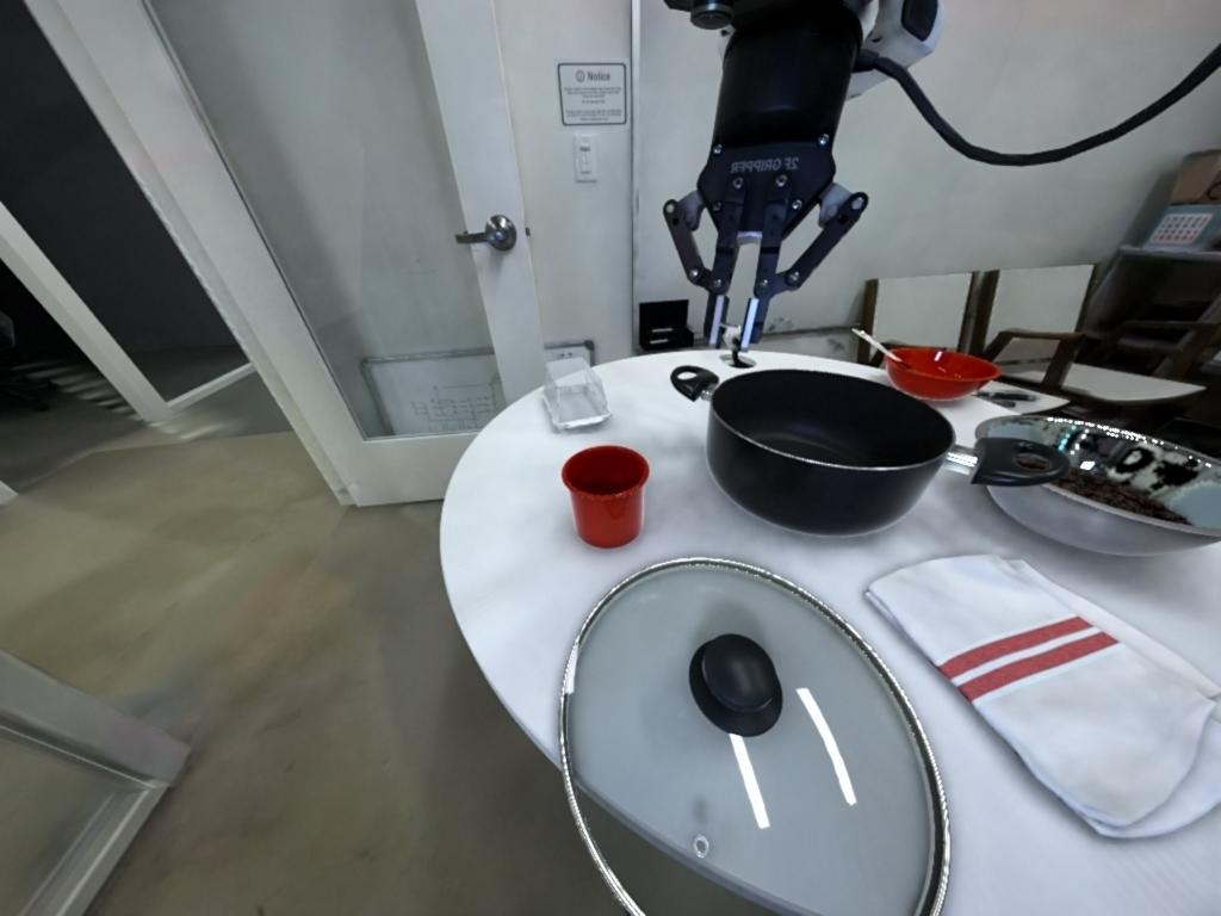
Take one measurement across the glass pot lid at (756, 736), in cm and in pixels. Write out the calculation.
Actual size ≈ 24.0 cm
Endpoints: (558, 736), (926, 736)
Size in pixels = 926 - 558 = 368 px
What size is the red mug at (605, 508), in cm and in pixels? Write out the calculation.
Actual size ≈ 11.4 cm
Endpoints: (605, 445), (605, 548)
Size in pixels = 548 - 445 = 103 px
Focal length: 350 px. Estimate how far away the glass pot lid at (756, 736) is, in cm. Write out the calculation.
Depth = focal length × actual size / size in pixels = 350 × 24.0 / 368 = 22.8 cm
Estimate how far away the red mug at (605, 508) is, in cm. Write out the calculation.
Depth = focal length × actual size / size in pixels = 350 × 11.4 / 103 = 38.7 cm
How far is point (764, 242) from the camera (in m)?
0.231
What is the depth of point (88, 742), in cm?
67.7
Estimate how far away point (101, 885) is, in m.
0.672
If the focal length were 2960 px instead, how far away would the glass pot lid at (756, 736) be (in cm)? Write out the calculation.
Depth = focal length × actual size / size in pixels = 2960 × 24.0 / 368 = 193.0 cm
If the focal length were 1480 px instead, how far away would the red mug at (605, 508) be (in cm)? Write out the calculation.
Depth = focal length × actual size / size in pixels = 1480 × 11.4 / 103 = 163.8 cm
